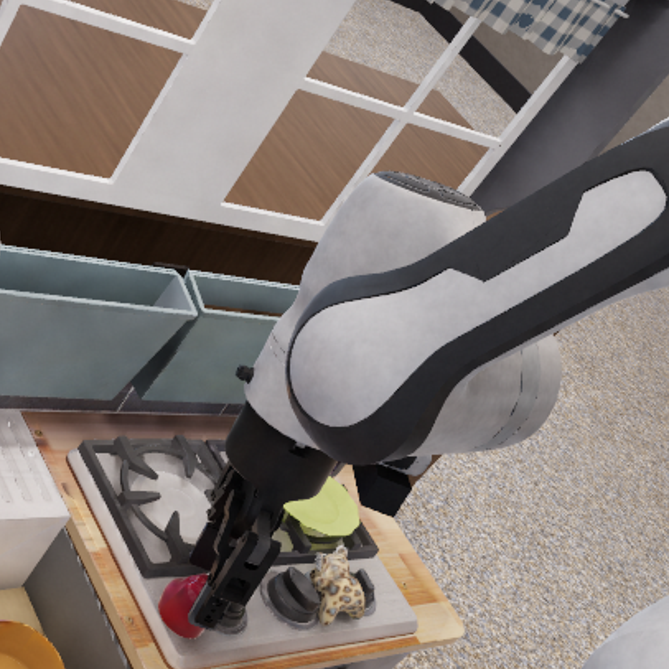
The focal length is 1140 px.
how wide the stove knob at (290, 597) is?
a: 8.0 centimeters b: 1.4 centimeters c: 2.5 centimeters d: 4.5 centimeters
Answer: d
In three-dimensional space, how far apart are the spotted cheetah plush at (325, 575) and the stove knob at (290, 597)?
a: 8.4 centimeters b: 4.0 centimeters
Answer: b
